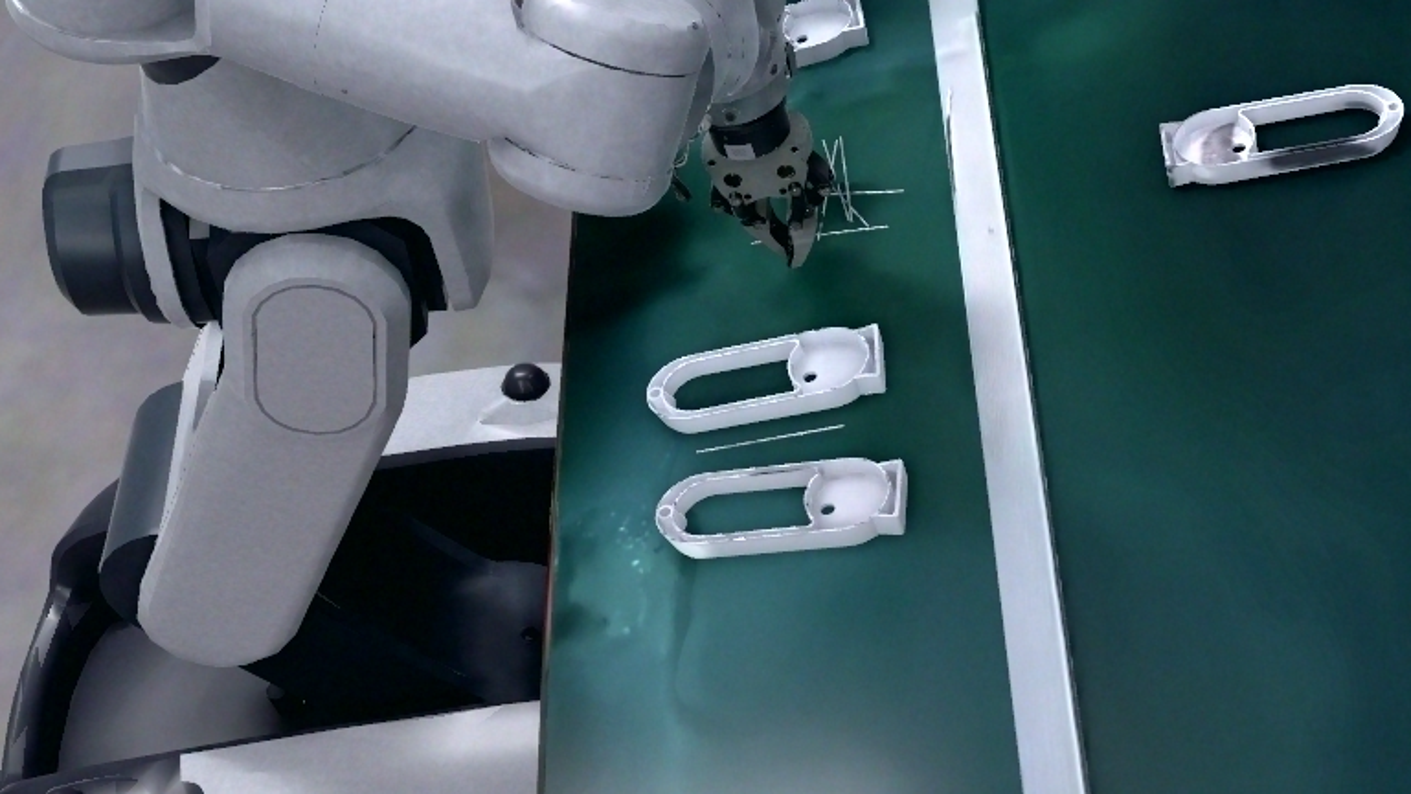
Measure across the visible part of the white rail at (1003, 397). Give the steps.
True span ≈ 3.9 cm
Opposite edges: (977, 401), (1033, 393)
Span in the image = √((1033 − 977)² + (401 − 393)²) = 57 px
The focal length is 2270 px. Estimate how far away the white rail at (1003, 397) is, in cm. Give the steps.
Depth = focal length × true span ÷ span in the image = 2270 × 3.9 ÷ 57 = 155.3 cm
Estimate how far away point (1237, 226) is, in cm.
161.5
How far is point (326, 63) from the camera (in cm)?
119.1
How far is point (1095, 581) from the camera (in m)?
1.44
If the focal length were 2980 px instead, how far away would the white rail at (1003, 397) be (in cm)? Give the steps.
Depth = focal length × true span ÷ span in the image = 2980 × 3.9 ÷ 57 = 203.9 cm
